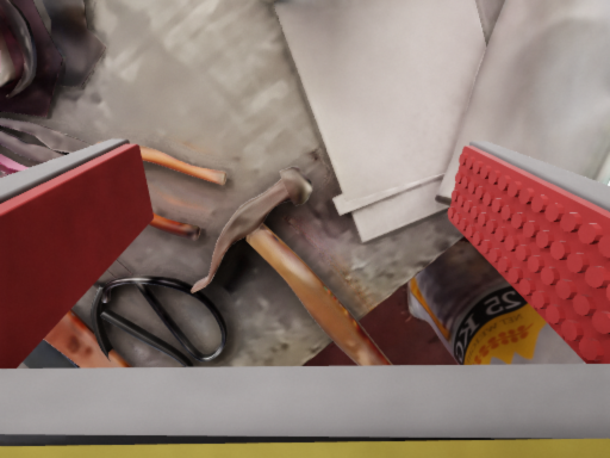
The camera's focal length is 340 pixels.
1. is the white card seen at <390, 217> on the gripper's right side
Yep
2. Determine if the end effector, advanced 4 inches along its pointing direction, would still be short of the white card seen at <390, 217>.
Yep
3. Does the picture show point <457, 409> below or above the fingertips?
Below
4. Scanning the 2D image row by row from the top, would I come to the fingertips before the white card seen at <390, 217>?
Yep
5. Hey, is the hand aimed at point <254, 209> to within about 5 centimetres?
Nope
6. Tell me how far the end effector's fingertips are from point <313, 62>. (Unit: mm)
200 millimetres
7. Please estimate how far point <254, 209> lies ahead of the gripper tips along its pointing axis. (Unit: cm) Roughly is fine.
14 centimetres
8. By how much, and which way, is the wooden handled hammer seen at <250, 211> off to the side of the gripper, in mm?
39 millimetres to the left
